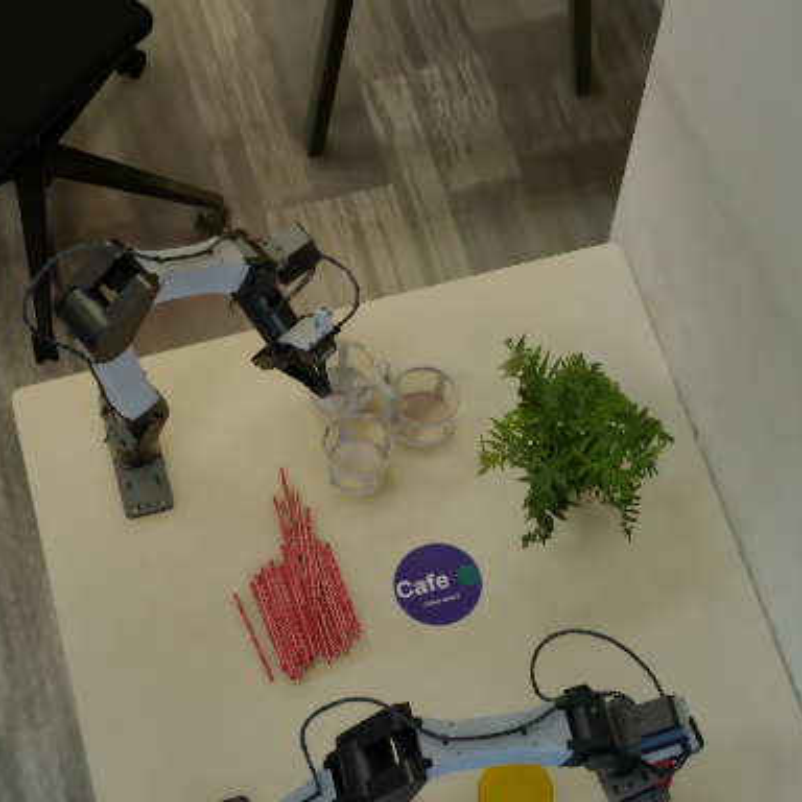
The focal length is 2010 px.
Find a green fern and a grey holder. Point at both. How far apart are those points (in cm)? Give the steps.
Green fern: at (552, 483), depth ≈ 259.9 cm
Grey holder: at (427, 422), depth ≈ 271.9 cm
Offset across the image ≈ 17.3 cm
Depth offset = 271.9 - 259.9 = 12.0 cm
Straight-line distance = √(offset across the image² + depth offset²) = √(17.3² + 12.0²) = 21.1 cm
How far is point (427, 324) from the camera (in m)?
2.880
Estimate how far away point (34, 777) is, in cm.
333.3
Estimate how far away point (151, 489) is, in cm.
277.5
